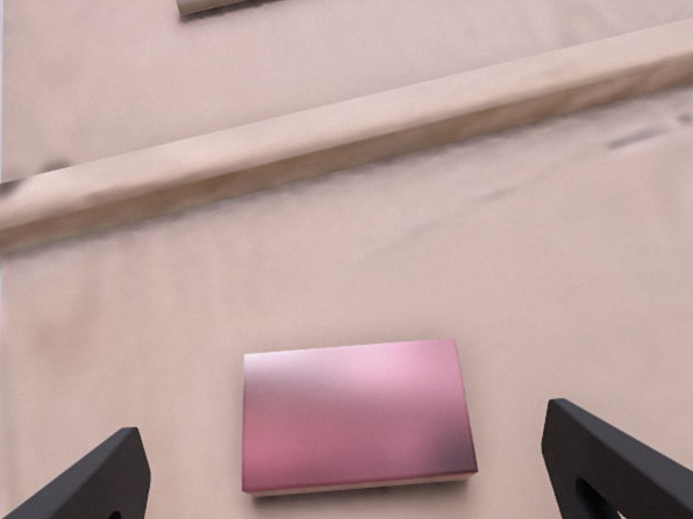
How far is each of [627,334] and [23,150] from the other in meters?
0.217

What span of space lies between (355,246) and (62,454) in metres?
0.104

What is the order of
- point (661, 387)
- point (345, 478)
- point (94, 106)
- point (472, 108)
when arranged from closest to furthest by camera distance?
1. point (345, 478)
2. point (661, 387)
3. point (472, 108)
4. point (94, 106)

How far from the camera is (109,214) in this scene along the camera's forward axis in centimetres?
17.5

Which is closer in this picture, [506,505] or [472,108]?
[506,505]

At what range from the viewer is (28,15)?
0.236 metres

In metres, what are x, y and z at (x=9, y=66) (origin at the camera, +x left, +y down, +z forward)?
(0.138, -0.079, 0.221)

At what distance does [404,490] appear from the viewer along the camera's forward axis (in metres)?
0.141

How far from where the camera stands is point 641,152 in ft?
0.630

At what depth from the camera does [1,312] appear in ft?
0.552

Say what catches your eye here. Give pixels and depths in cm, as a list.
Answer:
- eraser (349, 410): 13.7 cm

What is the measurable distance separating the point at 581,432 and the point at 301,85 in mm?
166

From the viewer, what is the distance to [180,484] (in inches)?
5.64

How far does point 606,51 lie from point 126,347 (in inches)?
7.65

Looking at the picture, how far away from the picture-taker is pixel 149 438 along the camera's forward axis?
0.489ft

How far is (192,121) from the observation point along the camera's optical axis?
0.204 meters

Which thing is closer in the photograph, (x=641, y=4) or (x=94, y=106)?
(x=94, y=106)

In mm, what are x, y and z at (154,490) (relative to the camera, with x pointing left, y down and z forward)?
(51, 62, 143)
